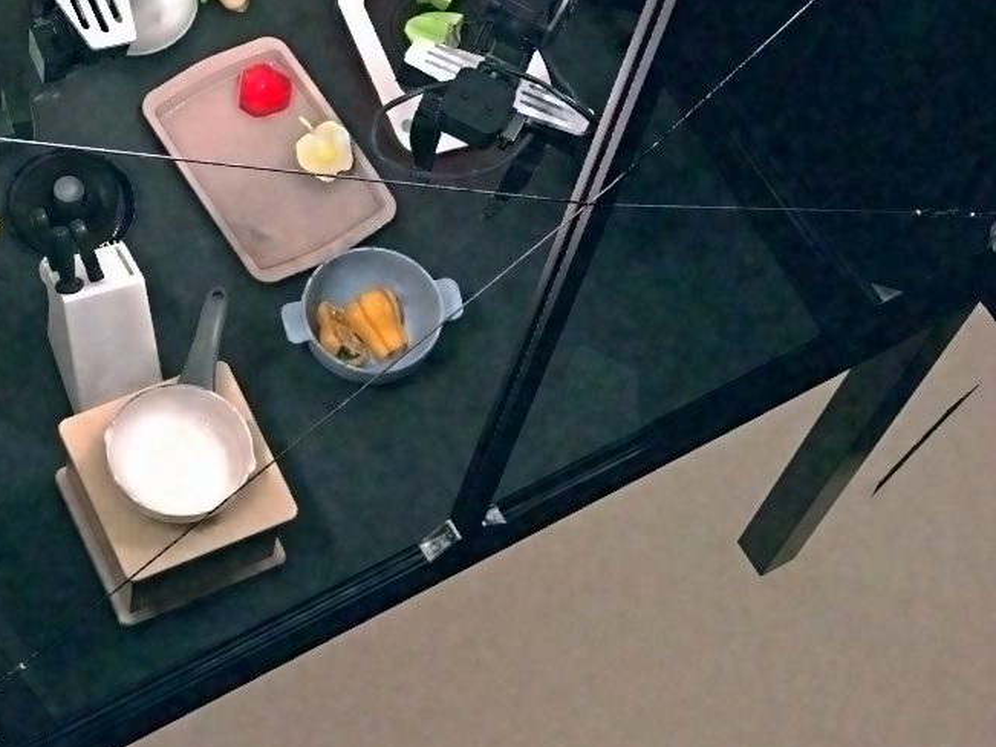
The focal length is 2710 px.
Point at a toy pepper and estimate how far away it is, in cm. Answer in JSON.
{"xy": [375, 326], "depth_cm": 232.7}
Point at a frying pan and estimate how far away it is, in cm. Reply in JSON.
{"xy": [176, 453], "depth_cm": 216.9}
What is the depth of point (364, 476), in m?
2.295
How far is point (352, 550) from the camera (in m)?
2.266
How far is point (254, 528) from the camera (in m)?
2.150
